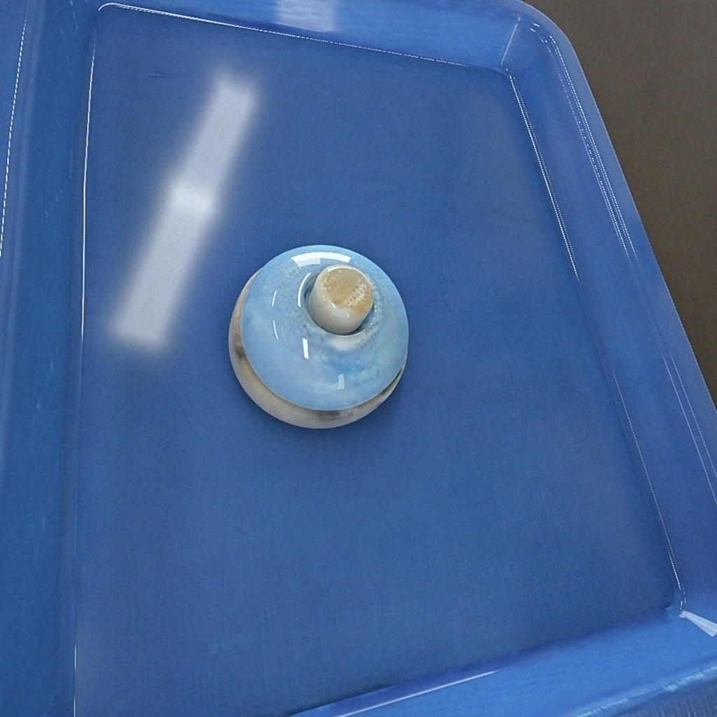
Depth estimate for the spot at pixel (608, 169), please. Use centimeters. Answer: 22.8 centimetres from the camera.
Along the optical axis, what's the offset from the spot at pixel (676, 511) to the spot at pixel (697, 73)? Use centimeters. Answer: Around 14.9 centimetres deeper.
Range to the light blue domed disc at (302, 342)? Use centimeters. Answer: 14.1 centimetres, roughly.
